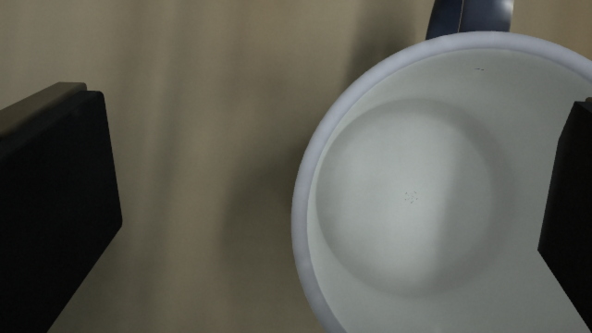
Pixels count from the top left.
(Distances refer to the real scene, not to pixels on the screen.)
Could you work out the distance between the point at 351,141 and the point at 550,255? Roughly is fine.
4 inches
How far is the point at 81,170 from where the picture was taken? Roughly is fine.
3 inches
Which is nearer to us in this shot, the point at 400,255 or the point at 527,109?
the point at 527,109
